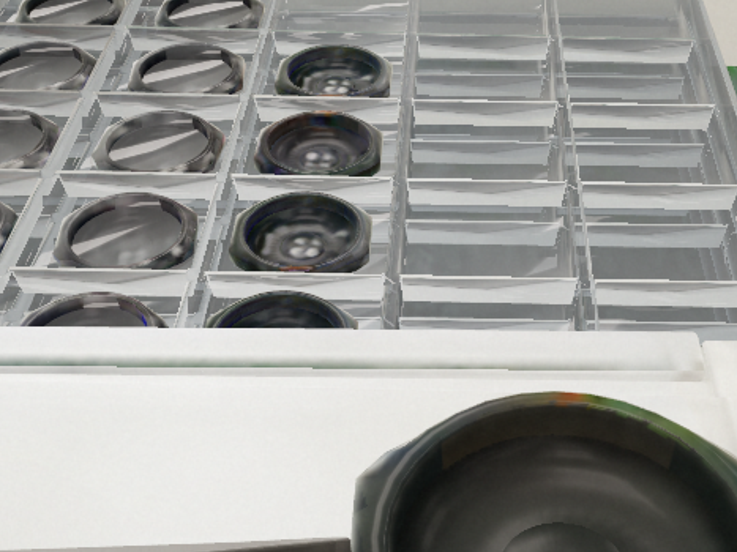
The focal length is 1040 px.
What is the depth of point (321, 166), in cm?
43.9
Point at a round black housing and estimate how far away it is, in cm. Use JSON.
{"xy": [359, 79], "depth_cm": 49.2}
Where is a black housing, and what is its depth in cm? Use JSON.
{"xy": [355, 153], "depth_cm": 44.8}
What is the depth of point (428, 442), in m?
0.134
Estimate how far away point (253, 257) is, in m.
0.383
